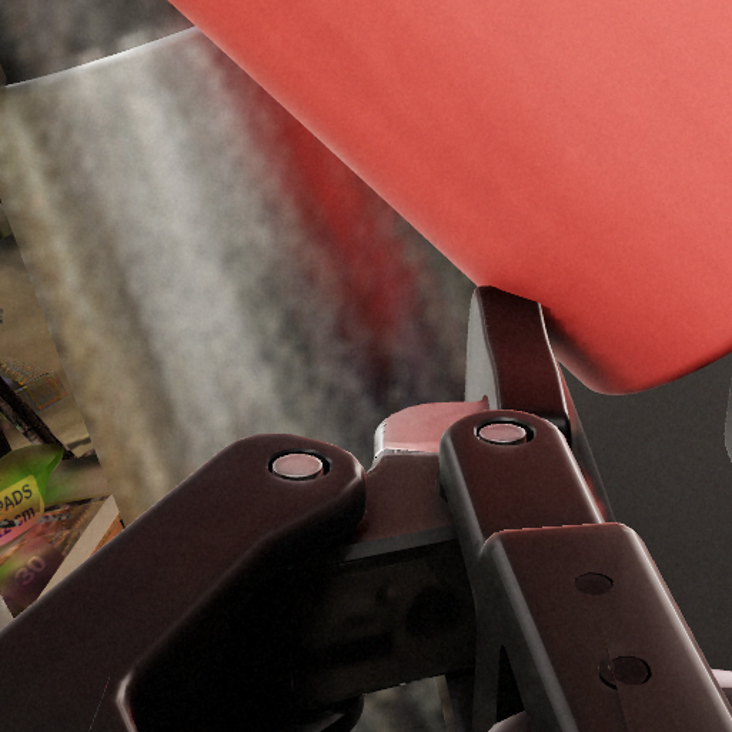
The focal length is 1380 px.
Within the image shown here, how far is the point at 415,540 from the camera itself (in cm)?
12.1

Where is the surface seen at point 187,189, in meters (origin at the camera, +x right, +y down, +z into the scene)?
(-0.028, -0.028, 0.216)

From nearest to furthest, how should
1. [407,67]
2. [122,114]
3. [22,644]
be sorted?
[22,644] → [407,67] → [122,114]

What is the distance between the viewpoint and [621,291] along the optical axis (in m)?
0.151

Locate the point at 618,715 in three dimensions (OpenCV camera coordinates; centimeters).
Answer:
(1.5, 2.1, 8.4)

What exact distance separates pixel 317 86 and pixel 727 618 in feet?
0.802

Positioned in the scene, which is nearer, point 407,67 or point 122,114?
point 407,67

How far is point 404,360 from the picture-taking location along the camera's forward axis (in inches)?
9.05

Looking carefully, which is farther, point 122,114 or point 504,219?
point 122,114

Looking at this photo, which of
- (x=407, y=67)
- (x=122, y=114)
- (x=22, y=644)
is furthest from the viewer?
(x=122, y=114)

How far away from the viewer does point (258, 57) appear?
0.156 meters

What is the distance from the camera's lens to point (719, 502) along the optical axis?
0.403 meters

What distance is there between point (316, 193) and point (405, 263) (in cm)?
2.0

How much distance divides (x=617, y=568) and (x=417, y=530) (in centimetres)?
2.7

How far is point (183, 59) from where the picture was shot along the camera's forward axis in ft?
0.688

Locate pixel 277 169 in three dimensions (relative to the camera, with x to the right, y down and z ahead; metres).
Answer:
(-0.014, -0.031, 0.216)

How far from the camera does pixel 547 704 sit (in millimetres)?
88

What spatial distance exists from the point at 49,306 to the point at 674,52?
13.7 centimetres

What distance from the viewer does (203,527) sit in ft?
0.365

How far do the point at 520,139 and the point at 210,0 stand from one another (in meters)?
0.038

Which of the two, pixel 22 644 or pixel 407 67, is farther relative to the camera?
pixel 407 67

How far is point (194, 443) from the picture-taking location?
23.3cm
